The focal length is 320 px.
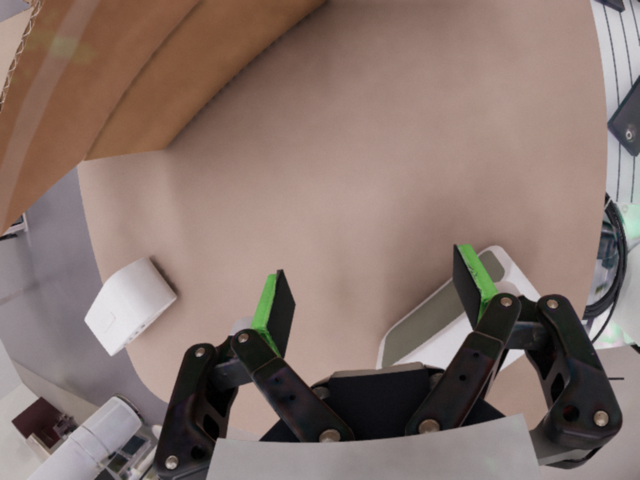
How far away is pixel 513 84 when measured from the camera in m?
0.195

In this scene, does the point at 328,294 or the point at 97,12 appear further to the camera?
the point at 328,294

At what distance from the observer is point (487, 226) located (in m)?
0.235

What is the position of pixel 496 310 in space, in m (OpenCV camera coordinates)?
(0.062, 0.025, 0.098)

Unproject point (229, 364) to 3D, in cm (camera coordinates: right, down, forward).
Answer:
(-3.5, 4.9, 11.3)

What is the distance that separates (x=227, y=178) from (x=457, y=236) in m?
0.210

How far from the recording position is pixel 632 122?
243 mm

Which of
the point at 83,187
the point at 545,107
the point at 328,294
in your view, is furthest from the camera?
the point at 83,187

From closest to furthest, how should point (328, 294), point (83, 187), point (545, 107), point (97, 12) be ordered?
point (97, 12) → point (545, 107) → point (328, 294) → point (83, 187)

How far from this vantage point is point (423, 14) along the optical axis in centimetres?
19.6

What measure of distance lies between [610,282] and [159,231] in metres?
0.592

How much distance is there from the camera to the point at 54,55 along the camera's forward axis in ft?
0.215

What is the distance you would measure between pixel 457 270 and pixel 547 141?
0.536 ft

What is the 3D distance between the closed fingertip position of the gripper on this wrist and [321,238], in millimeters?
116

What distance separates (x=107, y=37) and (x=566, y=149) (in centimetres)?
30.7

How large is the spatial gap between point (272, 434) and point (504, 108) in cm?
25.6

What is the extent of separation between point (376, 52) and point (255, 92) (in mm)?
108

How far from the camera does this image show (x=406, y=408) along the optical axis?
3.12 inches

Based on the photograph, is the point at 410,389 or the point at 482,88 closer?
the point at 410,389

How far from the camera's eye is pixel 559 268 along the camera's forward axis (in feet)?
0.739

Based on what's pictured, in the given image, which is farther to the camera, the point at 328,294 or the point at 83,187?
the point at 83,187

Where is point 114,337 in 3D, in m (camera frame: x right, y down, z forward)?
(-0.241, 0.114, 0.304)

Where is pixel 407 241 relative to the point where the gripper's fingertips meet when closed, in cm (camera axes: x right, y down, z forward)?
(4.7, -1.1, 9.4)

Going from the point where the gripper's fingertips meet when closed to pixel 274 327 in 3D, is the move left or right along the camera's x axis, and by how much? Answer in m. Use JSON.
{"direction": "left", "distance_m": 0.045}

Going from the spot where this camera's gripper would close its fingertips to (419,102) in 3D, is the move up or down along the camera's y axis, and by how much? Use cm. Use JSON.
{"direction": "up", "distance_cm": 11.8}

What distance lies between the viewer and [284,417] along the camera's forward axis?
0.080 m

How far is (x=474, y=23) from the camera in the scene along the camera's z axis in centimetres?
18.7
